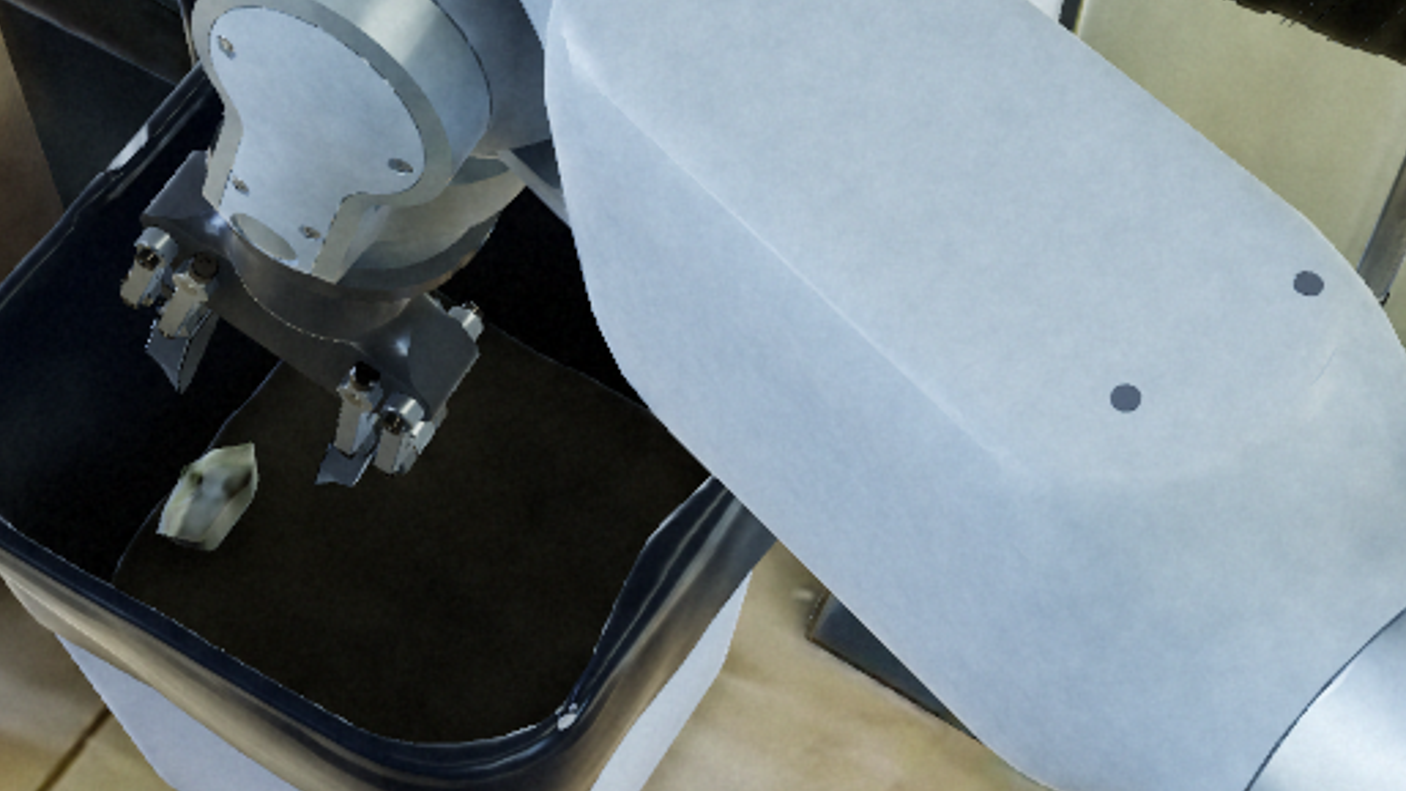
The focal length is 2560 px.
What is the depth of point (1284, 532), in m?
0.37
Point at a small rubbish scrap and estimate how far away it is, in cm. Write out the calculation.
Location: (206, 485)
Endpoints: (188, 547), (235, 446)
Size in pixels = sqrt((235 - 188)^2 + (547 - 446)^2) = 111 px
Physical size ≈ 4.1 cm
Depth = focal length * physical size / size in pixels = 2560 * 4.1 / 111 = 94.6 cm
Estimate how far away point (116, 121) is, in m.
1.06
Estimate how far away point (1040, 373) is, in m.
0.37
